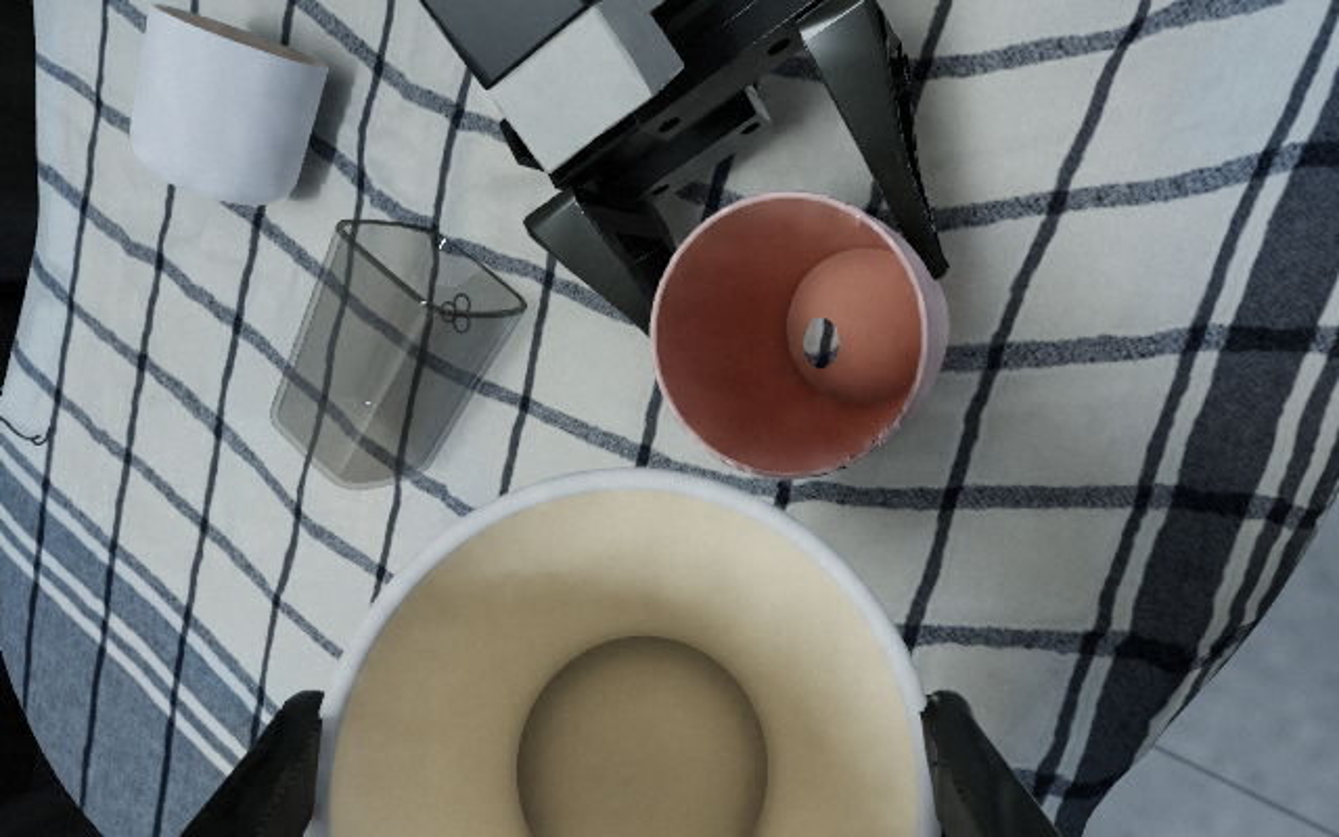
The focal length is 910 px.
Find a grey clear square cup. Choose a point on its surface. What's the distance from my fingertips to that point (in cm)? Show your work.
Where the fingertips would meet: pixel (629, 712), depth ≈ 11.5 cm
Grey clear square cup: pixel (377, 323), depth ≈ 33.3 cm
Forward = object depth - fingertip depth = 33.3 - 11.5 = 21.8 cm
Right of the fingertips ≈ -10.2 cm
Down from the fingertips ≈ -7.2 cm
Straight-line distance = sqrt(forward^2 + right^2 + down^2) = sqrt(21.8^2 + (-10.2)^2 + (-7.2)^2) = 25.1 cm
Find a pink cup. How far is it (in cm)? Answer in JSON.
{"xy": [724, 337], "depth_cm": 28.8}
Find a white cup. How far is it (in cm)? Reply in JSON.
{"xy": [229, 103], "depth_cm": 35.8}
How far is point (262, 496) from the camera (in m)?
0.45
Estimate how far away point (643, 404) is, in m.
0.37
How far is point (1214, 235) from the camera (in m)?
0.28
